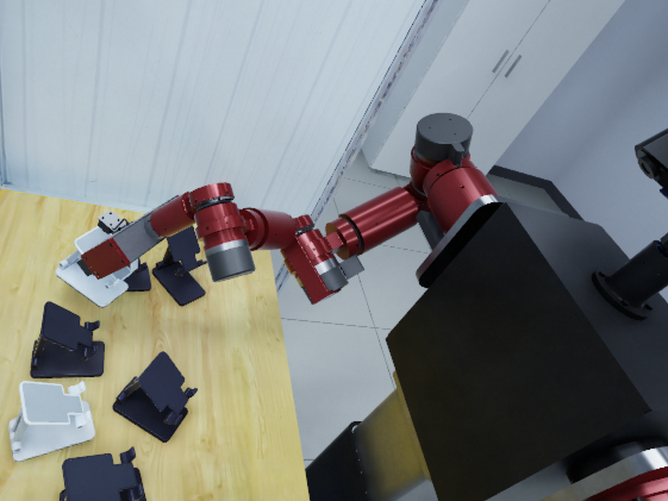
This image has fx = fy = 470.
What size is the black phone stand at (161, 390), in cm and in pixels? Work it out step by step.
True size ≈ 11.8 cm
Edges: (137, 426), (177, 369)
Size in pixels = sqrt((177 - 137)^2 + (426 - 369)^2) = 70 px
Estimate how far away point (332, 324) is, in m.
2.129
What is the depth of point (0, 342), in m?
0.783
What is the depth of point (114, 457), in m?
0.727
